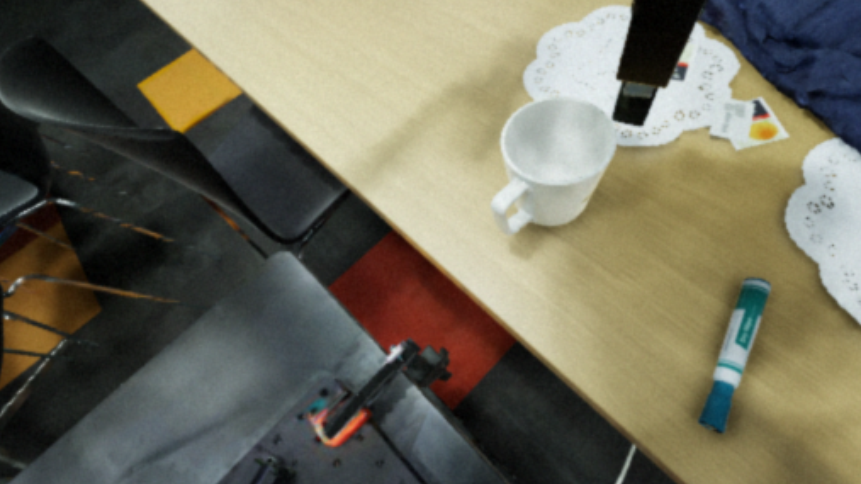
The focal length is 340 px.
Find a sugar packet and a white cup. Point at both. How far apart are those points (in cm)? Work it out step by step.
Sugar packet: pixel (734, 116), depth ≈ 37.2 cm
White cup: pixel (569, 131), depth ≈ 33.0 cm
Gap in the image plane ≈ 19.3 cm
Depth gap = 37.2 - 33.0 = 4.2 cm
Total distance = sqrt(gap in the image plane^2 + depth gap^2) = sqrt(19.3^2 + 4.2^2) = 19.8 cm
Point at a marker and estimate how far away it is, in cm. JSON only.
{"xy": [734, 355], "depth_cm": 27.0}
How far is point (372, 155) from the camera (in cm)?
42.9
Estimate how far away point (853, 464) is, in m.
0.248
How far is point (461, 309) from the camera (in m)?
1.112
